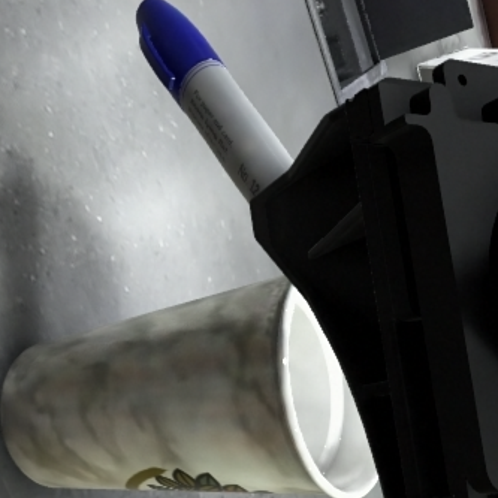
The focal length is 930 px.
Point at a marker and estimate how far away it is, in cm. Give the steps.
Location: (208, 83)
Opposite edges: (208, 145), (255, 110)
Apparent size = sqrt((255 - 208)^2 + (145 - 110)^2) = 59 px
True size: about 1.9 cm
Depth = focal length * true size / apparent size = 930 * 1.9 / 59 = 29.9 cm
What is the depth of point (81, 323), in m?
0.443
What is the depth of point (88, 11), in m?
0.478
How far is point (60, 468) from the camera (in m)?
0.381
